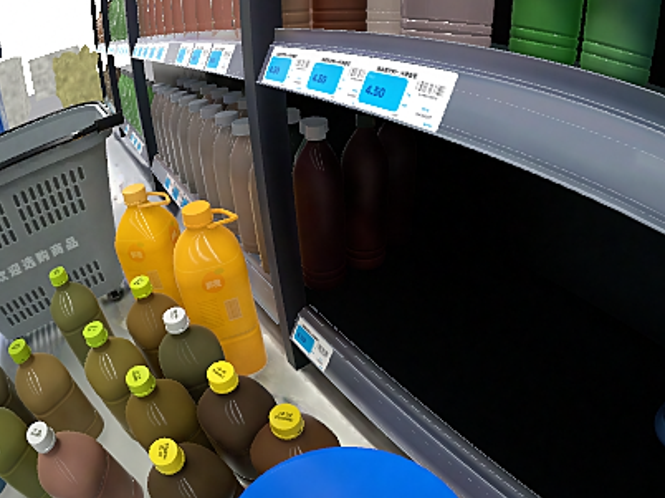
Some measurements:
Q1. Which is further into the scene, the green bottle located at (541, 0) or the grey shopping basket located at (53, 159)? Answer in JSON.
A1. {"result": "grey shopping basket"}

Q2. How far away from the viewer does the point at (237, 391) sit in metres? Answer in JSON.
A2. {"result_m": 0.403}

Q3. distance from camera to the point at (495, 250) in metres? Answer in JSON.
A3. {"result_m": 0.705}

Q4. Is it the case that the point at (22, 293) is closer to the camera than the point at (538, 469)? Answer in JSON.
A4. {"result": false}

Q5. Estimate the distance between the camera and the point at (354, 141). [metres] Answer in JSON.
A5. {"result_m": 0.560}

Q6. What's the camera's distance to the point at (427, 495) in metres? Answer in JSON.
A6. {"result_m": 0.053}

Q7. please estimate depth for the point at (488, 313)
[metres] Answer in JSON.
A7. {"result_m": 0.569}

